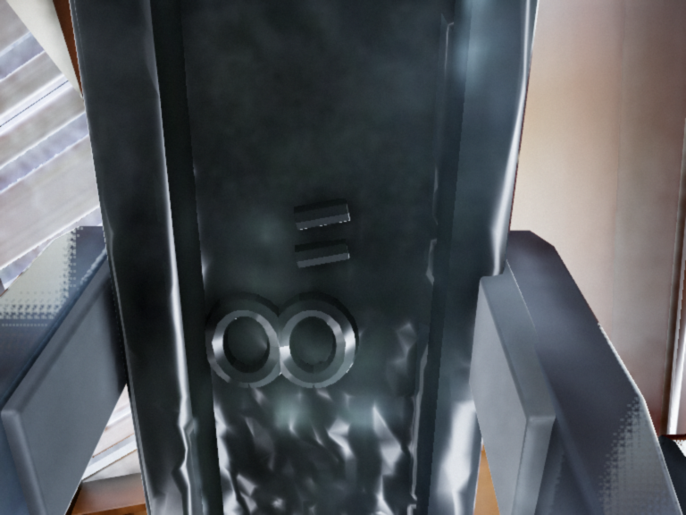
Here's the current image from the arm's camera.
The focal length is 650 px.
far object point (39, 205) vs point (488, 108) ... Point (39, 205)
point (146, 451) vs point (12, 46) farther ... Point (12, 46)
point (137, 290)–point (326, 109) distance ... 0.029 metres
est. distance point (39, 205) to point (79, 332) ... 0.280 metres
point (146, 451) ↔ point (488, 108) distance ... 0.059 metres
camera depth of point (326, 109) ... 0.072 metres
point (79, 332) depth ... 0.069 metres
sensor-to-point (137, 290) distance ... 0.073 metres
